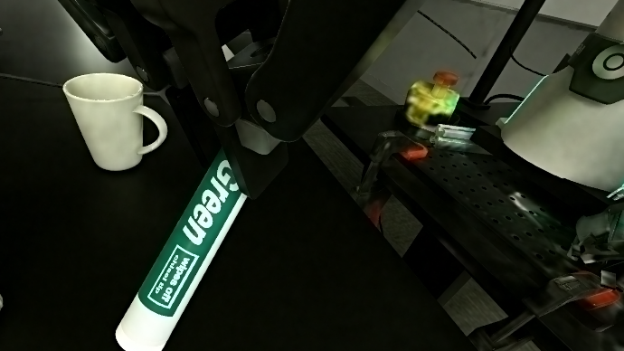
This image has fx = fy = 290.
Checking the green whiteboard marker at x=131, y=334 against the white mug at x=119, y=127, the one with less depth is the green whiteboard marker.
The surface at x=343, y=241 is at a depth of 363 millimetres.
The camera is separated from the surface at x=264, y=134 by 70 millimetres.
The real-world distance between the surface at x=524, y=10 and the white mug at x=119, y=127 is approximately 755 millimetres.
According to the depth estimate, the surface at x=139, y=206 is 323 millimetres from the camera.
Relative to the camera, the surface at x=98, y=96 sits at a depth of 341 millimetres.
